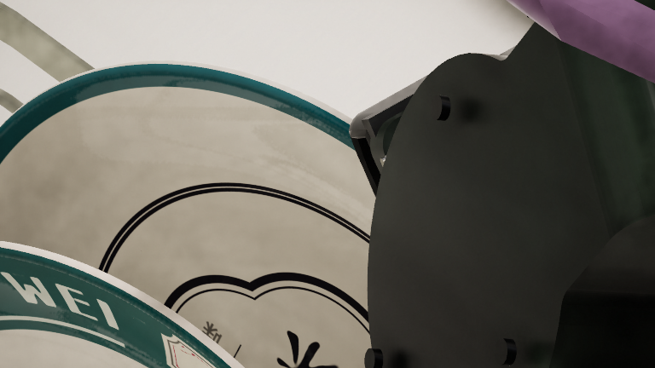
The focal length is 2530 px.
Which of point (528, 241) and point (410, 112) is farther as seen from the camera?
point (410, 112)

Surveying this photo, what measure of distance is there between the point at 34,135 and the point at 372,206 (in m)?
0.086

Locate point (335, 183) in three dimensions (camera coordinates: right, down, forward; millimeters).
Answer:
(2, 0, 546)

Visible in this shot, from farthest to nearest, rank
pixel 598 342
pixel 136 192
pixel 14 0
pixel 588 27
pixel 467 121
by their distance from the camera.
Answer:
pixel 14 0
pixel 136 192
pixel 467 121
pixel 598 342
pixel 588 27

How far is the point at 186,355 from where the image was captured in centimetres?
50.4

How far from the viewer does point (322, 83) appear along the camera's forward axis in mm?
760

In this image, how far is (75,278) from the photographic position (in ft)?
1.662

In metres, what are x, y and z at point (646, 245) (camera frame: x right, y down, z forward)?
(0.038, 0.007, 0.303)

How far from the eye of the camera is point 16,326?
538mm

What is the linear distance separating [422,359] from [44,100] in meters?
0.244

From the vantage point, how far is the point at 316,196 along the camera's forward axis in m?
0.554

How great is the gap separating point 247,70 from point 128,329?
0.253 meters

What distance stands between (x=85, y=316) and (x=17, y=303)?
19 mm

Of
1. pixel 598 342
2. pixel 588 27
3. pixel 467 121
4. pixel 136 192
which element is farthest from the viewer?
pixel 136 192

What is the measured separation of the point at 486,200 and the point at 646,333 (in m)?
0.029

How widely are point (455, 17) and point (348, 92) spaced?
0.046 m

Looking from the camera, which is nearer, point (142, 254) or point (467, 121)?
point (467, 121)

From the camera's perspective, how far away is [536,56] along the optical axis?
0.320 meters

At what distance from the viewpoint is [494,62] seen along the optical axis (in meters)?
0.330

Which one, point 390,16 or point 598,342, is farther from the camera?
point 390,16

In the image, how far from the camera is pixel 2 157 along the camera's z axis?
1.925 feet

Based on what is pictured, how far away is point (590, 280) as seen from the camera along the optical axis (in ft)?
1.010

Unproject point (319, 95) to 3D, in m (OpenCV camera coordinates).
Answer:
(-0.002, -0.026, 0.757)
